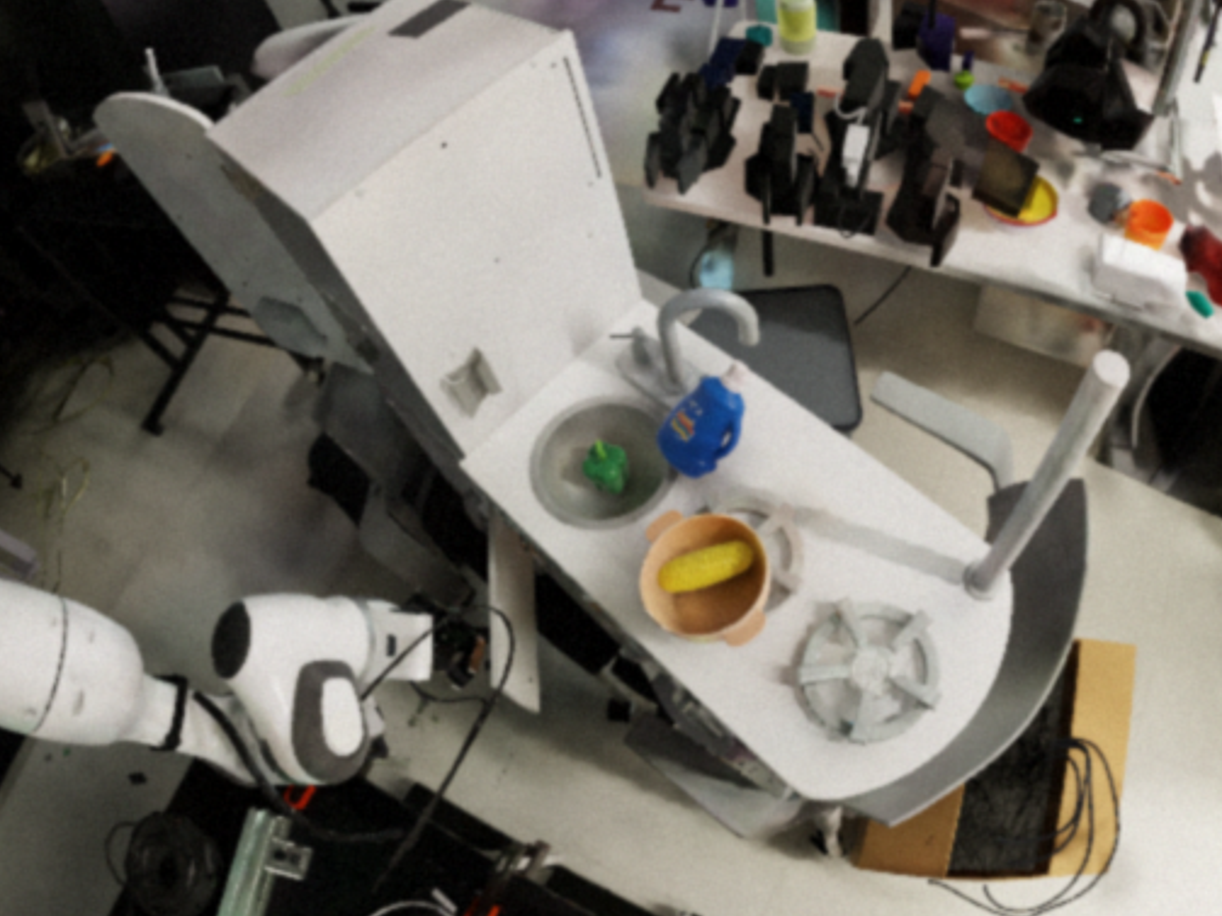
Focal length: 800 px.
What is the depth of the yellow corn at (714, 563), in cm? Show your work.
Real size ≈ 9.1 cm
Edge pixels: (658, 582), (751, 551)
Size in the image = sqrt((751 - 658)^2 + (582 - 551)^2) = 98 px
Depth = focal length * real size / size in the image = 800 * 9.1 / 98 = 74.3 cm
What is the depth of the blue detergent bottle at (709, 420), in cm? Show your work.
Real size ≈ 9.8 cm
Edge pixels: (673, 467), (733, 391)
Size in the image = sqrt((733 - 673)^2 + (467 - 391)^2) = 97 px
Depth = focal length * real size / size in the image = 800 * 9.8 / 97 = 80.8 cm
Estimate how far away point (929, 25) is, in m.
1.36
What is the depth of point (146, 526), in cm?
214.7
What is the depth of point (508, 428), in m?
0.91
